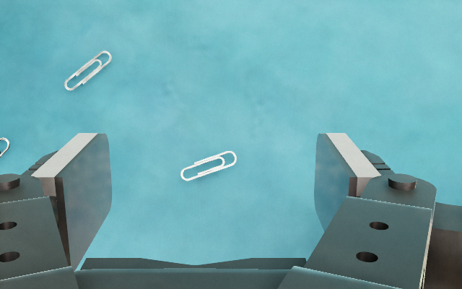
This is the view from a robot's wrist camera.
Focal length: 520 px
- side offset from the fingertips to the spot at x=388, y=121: right: 8 cm
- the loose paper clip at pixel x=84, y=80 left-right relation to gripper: left
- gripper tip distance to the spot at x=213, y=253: 11 cm
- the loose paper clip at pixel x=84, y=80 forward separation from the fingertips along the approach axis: 13 cm
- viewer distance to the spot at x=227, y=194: 25 cm
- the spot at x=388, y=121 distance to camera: 25 cm
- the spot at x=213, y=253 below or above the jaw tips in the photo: below
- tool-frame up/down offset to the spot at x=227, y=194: down: 5 cm
